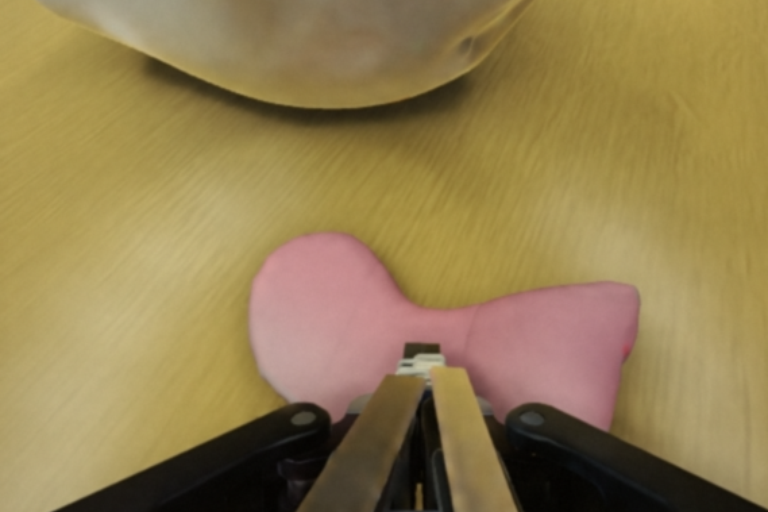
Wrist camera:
<question>Along the approach direction, how far must the gripper still advance to reach pixel [111, 251] (inches)? A rough figure will do.</question>
<answer>3 inches</answer>
<question>How far do I shift left or right to line up with pixel [111, 251]?
1. left 6 inches 2. right 6 inches</question>
<answer>1</answer>
<question>Fingertips: closer than 3.9 inches to pixel [46, 458]?
1. Yes 2. No</question>
<answer>2</answer>
<question>Up or down, and how much, to bring the fingers in line with pixel [111, 251] in the wrist camera picture?
1. up 1 inch 2. down 1 inch</question>
<answer>1</answer>
<question>Is pixel [641, 369] at a distance of less than 2 inches from the tips of the gripper fingers?
1. Yes 2. No</question>
<answer>2</answer>
